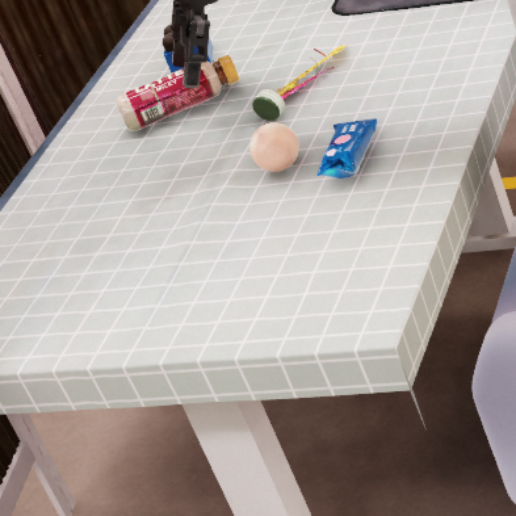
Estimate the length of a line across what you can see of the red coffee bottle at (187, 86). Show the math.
Actual size ≈ 15.5 cm
Edges: (122, 115), (224, 71)
Size in pixels = sqrt((224 - 122)^2 + (115 - 71)^2) = 111 px
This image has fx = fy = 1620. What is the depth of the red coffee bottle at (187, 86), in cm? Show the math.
Depth = focal length * actual size / size in pixels = 1620 * 15.5 / 111 = 226.2 cm
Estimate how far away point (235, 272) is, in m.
1.895
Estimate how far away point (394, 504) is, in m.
2.588
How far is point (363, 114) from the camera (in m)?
2.133
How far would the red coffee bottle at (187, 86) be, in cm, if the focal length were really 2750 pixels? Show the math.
Depth = focal length * actual size / size in pixels = 2750 * 15.5 / 111 = 384.0 cm
